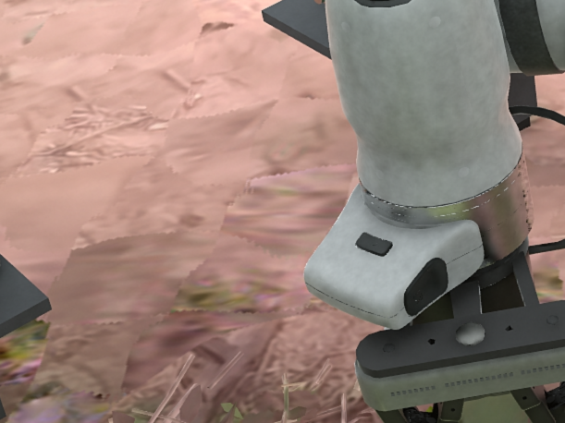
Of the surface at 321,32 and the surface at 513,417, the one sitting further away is the surface at 321,32.
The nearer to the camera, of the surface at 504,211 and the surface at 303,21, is the surface at 504,211.
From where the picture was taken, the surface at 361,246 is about 899 millimetres away.
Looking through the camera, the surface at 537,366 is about 881 millimetres away.
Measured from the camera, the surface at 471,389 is 891 millimetres away.
